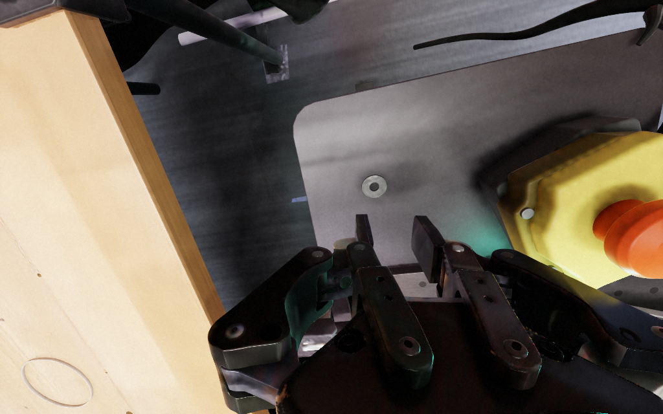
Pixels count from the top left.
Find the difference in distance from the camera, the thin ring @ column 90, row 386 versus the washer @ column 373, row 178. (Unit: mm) 96 millimetres
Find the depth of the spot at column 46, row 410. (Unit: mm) 339 millimetres
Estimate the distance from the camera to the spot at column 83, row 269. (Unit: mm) 253 millimetres
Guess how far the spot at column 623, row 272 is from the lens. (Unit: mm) 166 millimetres
